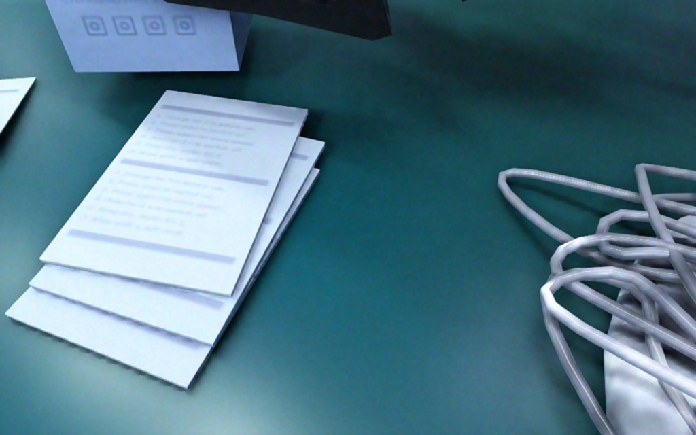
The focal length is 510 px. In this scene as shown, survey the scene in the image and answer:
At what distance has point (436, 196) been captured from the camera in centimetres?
17.4

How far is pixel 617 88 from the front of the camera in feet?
0.720

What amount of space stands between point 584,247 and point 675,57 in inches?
6.12

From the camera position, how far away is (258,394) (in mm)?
127

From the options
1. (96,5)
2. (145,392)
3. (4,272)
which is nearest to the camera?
(145,392)

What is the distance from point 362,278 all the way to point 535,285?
2.01 inches

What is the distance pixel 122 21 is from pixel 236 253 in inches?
3.92

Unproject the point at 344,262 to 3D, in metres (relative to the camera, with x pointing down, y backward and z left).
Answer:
(0.014, -0.155, 0.001)

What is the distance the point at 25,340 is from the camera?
136mm

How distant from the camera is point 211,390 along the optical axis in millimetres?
128

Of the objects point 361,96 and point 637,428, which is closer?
point 637,428

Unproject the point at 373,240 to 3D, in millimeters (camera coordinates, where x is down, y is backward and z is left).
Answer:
(7, -161, -8)

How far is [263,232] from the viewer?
0.510 ft

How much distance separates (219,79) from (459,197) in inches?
4.57

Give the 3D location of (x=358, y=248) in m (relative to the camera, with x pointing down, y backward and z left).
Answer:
(0.010, -0.159, -0.003)

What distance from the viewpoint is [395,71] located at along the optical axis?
0.226 m

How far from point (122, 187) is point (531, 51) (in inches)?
7.43

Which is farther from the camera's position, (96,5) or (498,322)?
(96,5)

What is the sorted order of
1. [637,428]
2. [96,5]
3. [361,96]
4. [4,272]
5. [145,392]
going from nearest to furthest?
[637,428], [145,392], [4,272], [96,5], [361,96]

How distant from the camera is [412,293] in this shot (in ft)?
0.485

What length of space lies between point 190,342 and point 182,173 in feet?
0.199

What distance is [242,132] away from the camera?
183 mm
